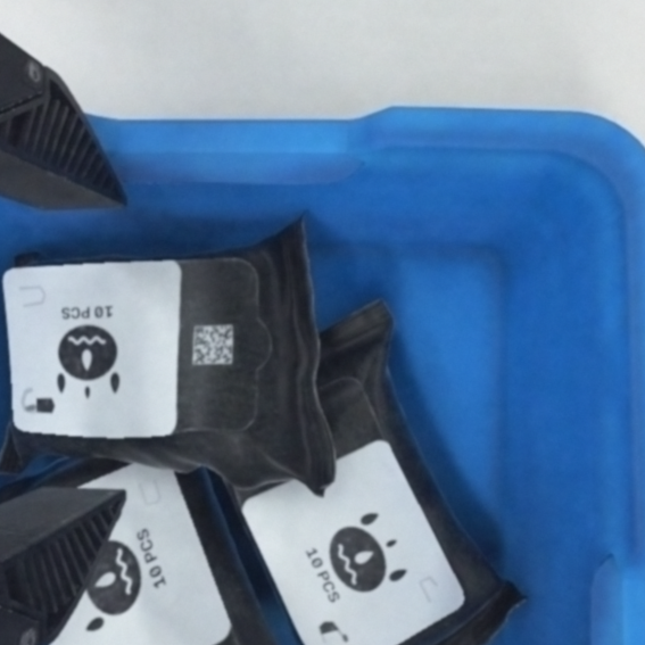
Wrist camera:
- distance camera to the black packet at (176, 365): 19.0 centimeters
- distance camera to the spot at (209, 30): 25.1 centimeters
- distance camera to the spot at (339, 211): 20.8 centimeters
- distance camera to the spot at (576, 419): 18.8 centimeters
- distance camera to the spot at (528, 118): 16.5 centimeters
- distance camera to the spot at (302, 121): 18.1 centimeters
